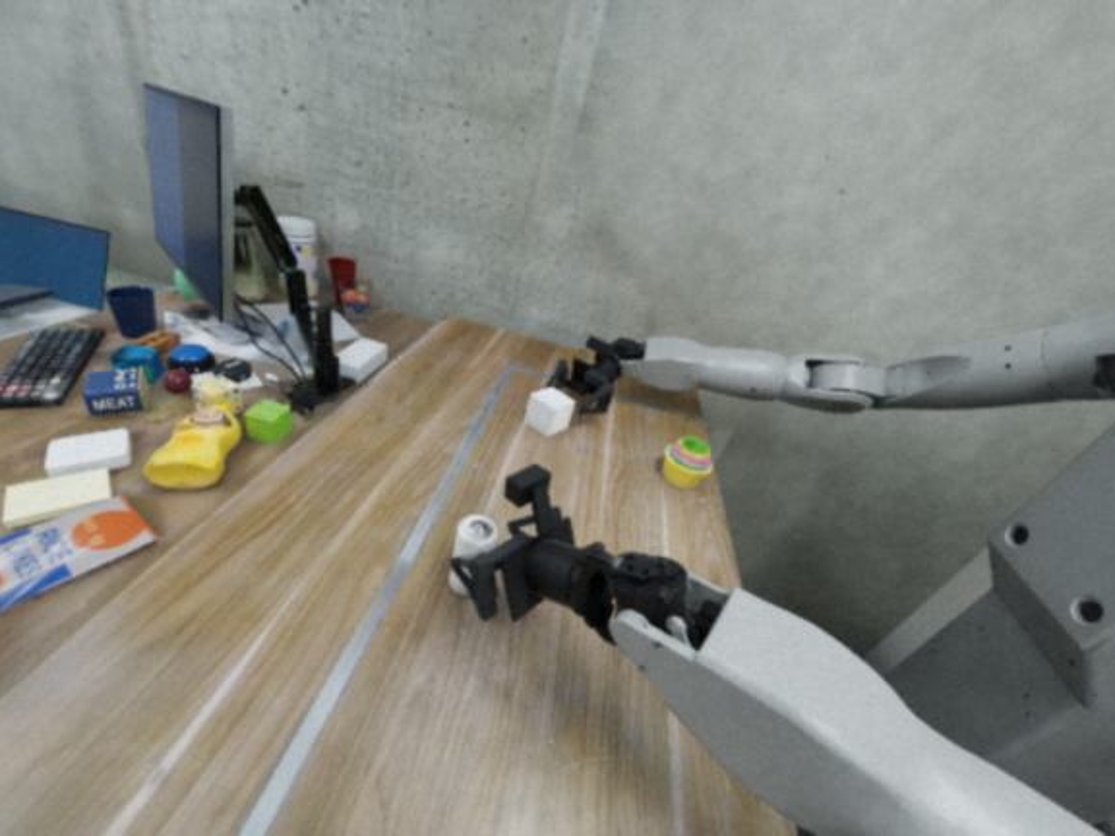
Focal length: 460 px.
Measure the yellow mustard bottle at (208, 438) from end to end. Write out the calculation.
Physical size ≈ 17.1 cm
Edges: (168, 487), (232, 410)
Size in pixels = √((232 − 168)² + (487 − 410)²) = 100 px
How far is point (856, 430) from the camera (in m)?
1.219
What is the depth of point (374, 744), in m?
0.432
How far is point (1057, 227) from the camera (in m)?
0.920
